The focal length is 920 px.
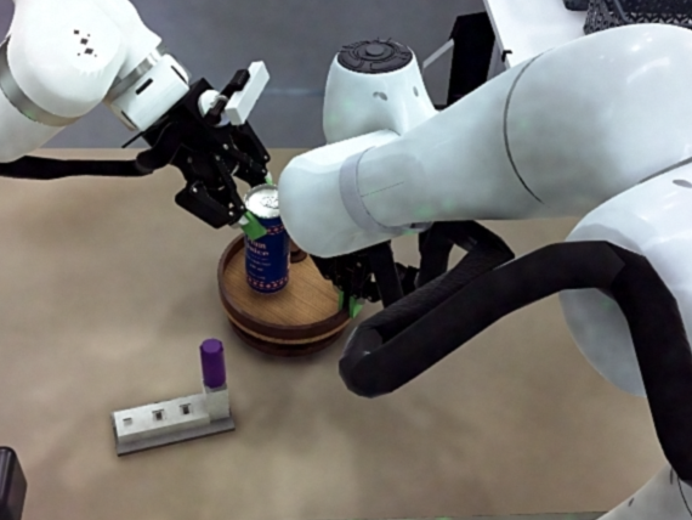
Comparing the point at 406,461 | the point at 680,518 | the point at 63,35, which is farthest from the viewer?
the point at 406,461

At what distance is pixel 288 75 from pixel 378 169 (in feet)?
7.703

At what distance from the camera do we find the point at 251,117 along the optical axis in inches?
109.61

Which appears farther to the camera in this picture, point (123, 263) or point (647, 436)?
point (123, 263)

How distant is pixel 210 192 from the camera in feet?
3.260

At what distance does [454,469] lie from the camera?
1011 mm

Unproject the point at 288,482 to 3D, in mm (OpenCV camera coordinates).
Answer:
(-62, 240, 987)

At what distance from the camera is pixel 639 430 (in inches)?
41.74

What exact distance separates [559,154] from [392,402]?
595 millimetres

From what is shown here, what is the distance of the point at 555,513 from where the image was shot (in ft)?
3.224

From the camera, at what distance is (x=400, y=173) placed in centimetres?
63.7

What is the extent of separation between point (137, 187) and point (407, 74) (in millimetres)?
593

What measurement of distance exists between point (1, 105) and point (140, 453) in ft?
1.309

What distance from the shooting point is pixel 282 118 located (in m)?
2.789

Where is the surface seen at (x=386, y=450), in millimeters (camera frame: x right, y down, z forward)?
(45, 211, 1022)

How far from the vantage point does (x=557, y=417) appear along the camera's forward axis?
3.497ft

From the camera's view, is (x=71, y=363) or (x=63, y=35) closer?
(x=63, y=35)

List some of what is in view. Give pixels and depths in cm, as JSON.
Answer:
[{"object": "light grey block", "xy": [196, 418], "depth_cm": 100.8}, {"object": "screwdriver", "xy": [209, 362], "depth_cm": 94.8}]
